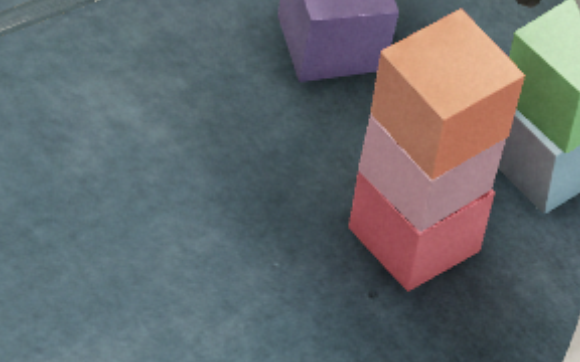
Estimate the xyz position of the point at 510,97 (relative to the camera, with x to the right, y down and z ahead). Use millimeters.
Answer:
(148, -56, 1652)

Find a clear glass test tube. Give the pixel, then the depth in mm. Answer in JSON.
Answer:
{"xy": [33, 11], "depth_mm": 1880}

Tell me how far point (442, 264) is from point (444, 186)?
0.108 m

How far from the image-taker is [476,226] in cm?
177.2

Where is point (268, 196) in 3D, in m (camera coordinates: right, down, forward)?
(-0.016, 0.011, 1.816)

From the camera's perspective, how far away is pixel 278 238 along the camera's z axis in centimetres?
179.3

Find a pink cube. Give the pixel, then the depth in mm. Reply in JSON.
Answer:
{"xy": [409, 190], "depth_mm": 1703}

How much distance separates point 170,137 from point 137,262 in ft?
0.394

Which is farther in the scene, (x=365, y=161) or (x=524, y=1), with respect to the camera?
(x=365, y=161)

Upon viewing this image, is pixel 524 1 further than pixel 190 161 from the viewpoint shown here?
No

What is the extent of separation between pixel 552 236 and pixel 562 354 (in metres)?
0.107

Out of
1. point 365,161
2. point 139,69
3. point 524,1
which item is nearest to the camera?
point 524,1

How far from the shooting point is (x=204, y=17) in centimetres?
192.0

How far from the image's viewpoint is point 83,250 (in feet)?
5.792

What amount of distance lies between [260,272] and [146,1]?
272 mm

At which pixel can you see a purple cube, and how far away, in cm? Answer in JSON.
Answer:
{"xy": [345, 25], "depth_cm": 185.0}

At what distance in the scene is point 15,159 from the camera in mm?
1810

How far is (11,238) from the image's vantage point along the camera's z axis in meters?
1.765

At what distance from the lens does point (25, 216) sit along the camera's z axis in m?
1.778

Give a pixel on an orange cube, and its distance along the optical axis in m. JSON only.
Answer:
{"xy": [446, 123], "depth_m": 1.618}

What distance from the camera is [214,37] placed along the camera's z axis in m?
1.908
